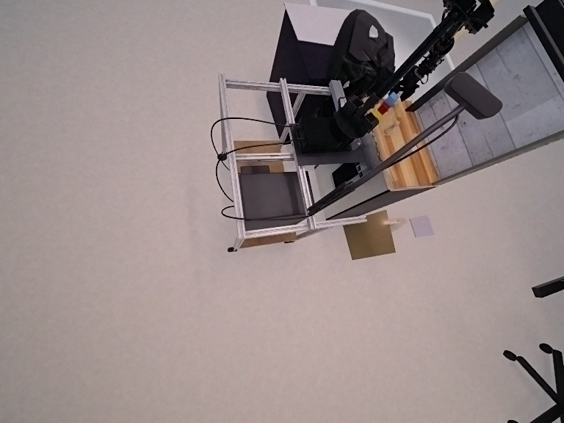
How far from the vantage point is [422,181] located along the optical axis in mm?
768

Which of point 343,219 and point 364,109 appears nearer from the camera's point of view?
point 364,109

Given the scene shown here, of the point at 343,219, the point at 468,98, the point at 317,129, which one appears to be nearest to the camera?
the point at 468,98

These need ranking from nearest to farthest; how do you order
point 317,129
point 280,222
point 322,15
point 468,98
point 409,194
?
point 468,98
point 317,129
point 280,222
point 409,194
point 322,15

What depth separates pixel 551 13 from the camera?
494 mm

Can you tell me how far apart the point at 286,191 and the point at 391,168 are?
0.407 meters

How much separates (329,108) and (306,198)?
639 mm

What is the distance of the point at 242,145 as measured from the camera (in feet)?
3.347

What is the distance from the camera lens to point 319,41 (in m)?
0.891

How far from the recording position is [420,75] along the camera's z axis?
696 mm

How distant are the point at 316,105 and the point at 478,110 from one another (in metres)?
0.787

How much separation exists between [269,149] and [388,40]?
2.471ft

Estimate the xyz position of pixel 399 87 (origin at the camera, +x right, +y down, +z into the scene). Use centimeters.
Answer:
(43.1, -45.8, 73.6)

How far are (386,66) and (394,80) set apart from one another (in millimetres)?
503

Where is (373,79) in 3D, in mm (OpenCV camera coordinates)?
(398, -574, 872)

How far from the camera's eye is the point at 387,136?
2.559 ft

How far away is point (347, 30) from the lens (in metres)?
0.918

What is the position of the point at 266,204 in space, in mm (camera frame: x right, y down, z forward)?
(-52, -23, 654)

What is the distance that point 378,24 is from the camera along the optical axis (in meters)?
0.998

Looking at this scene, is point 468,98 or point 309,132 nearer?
point 468,98

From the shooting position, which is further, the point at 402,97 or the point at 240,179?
the point at 402,97

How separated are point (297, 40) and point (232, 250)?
3.235ft

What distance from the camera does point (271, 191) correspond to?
0.670 meters
